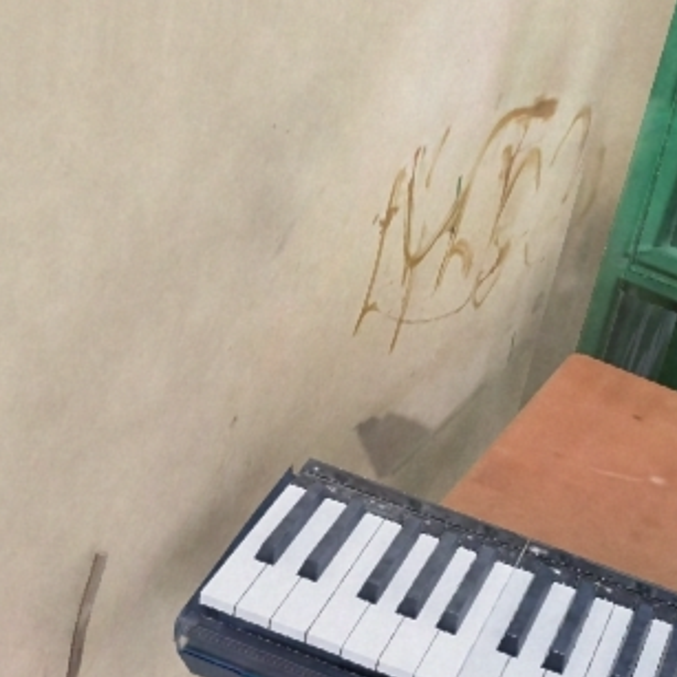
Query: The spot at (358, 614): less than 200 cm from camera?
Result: Yes.
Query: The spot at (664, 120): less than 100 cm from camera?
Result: No.
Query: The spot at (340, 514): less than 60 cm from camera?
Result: No.
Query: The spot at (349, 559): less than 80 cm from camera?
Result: No.
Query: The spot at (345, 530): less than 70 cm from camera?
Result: No.
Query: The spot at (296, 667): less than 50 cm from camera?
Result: No.
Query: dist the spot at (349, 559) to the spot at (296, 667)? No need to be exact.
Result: Just about 9 cm.
